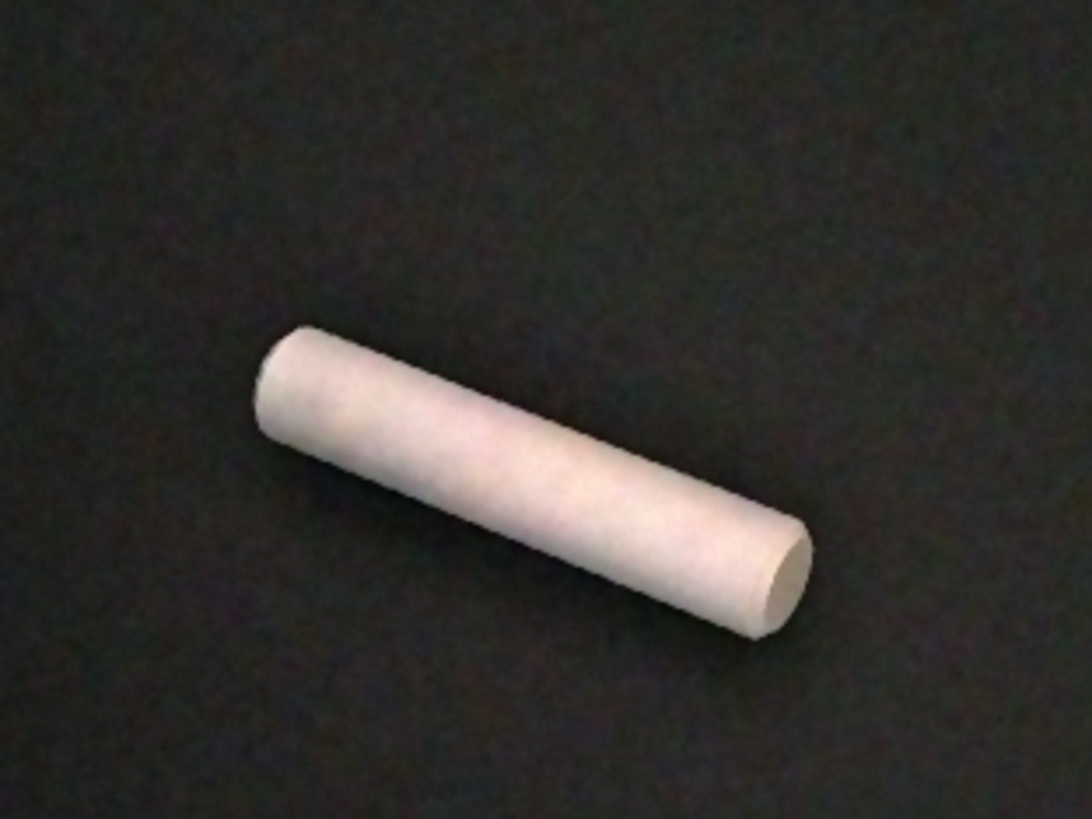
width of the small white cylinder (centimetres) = 1.0
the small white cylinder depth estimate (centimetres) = 23.1
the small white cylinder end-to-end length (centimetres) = 4.9
